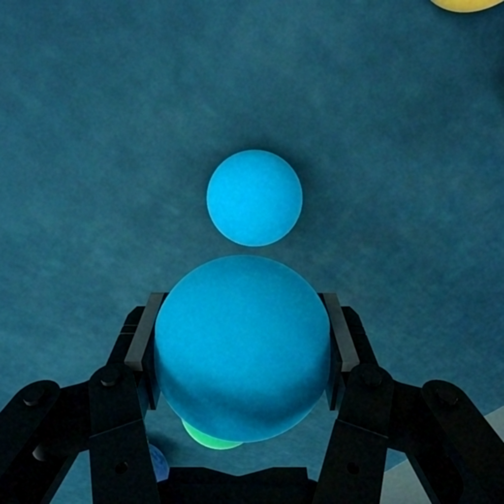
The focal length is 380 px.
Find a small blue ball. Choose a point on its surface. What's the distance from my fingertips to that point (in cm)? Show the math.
Where the fingertips would meet: pixel (243, 315), depth ≈ 14.8 cm
Small blue ball: pixel (252, 190), depth ≈ 17.8 cm
Ahead = object depth - fingertip depth = 17.8 - 14.8 = 3.0 cm
Right of the fingertips ≈ 0.3 cm
Down from the fingertips ≈ -5.3 cm
Total distance = √(ahead² + right² + down²) = √(3.0² + 0.3² + (-5.3)²) = 6.1 cm
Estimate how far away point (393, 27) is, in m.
0.184
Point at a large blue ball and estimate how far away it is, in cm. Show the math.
Location: (275, 343)
Edges: (242, 254), (242, 442)
Apparent span = 442 - 254 = 188 px
Actual span ≈ 5.7 cm
Distance from the camera = focal length × actual span / apparent span = 380 × 5.7 / 188 = 11.5 cm
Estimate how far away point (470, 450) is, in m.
0.088
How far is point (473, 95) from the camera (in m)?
0.200
